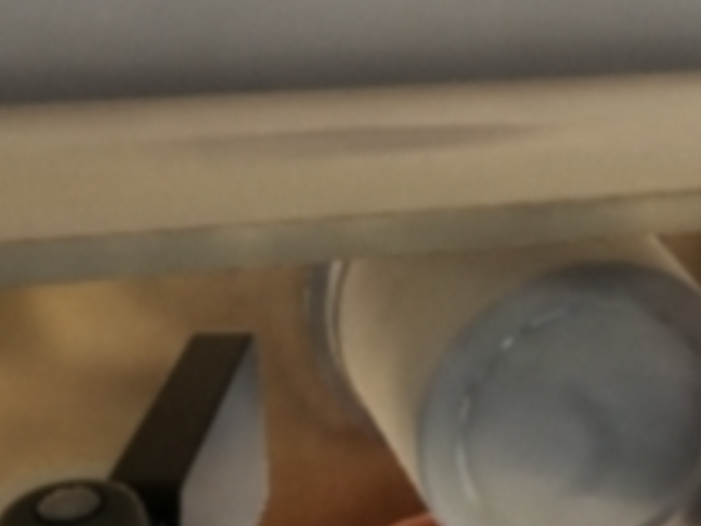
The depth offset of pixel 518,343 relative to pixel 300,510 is -5.1 cm.
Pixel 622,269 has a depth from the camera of 13.4 cm.
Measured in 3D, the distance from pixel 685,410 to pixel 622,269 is 1.8 cm.
